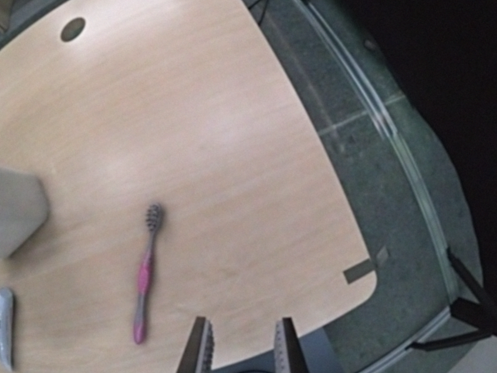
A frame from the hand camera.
In gripper-forward terms, how far away is the pink toothbrush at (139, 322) from the tips?
~0.098 m.

Is the pink toothbrush to the gripper's left or to its right?
Left.

With respect to the TCP, which is closer, the point at (238, 243) or the white toothpaste tube seen at (8, 312)?
The point at (238, 243).

What's the fingertip-to-target distance if the target is the point at (318, 249)?
~0.176 m.

How far is the point at (43, 176) from the end effector fingertips?
~0.312 m.

